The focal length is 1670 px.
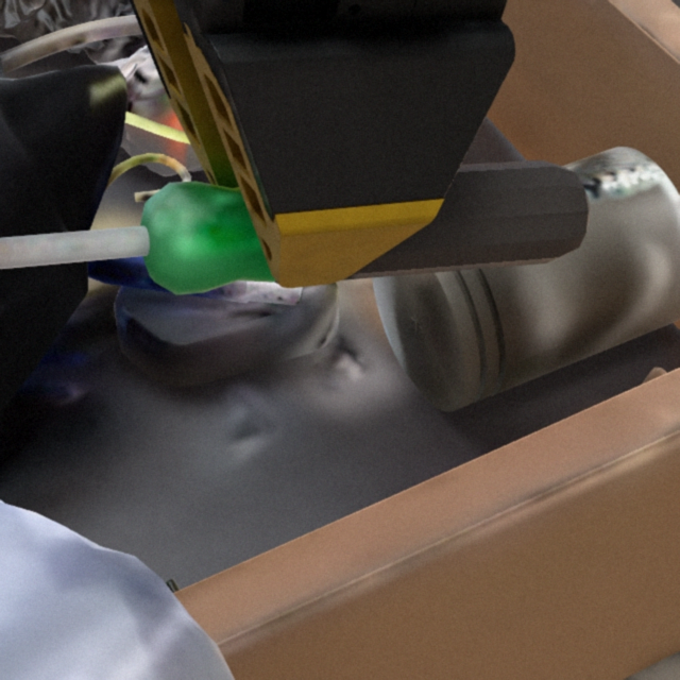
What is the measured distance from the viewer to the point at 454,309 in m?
0.447

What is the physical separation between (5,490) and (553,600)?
0.157 metres

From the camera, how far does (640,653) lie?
17.85 inches

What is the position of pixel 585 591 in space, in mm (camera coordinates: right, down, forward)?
(61, 63, 415)

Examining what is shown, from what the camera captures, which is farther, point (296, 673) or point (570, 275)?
point (570, 275)

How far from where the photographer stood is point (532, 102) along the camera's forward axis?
1.899 ft

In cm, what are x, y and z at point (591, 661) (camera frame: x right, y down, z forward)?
(6.7, 8.5, 44.1)

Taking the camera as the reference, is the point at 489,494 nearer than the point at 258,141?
No

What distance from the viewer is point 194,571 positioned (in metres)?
0.444

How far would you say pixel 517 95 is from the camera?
0.587 metres

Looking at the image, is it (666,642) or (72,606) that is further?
(666,642)

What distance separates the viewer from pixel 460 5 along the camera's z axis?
31.7cm

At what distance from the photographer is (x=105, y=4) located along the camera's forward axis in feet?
1.933

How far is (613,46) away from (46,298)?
0.640 feet

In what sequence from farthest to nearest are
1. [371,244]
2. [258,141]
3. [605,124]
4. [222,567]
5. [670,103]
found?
[605,124] > [670,103] > [222,567] > [371,244] > [258,141]

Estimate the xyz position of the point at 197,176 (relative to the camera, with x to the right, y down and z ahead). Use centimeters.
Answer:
(-4.8, -5.4, 55.6)

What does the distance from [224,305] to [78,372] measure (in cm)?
4.9

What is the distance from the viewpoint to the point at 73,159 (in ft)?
1.552

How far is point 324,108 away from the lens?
0.310m

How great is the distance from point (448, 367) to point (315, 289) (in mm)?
54

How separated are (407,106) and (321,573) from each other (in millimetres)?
107

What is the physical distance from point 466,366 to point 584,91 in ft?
0.441

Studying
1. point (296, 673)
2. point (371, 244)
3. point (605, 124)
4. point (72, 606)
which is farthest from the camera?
point (605, 124)
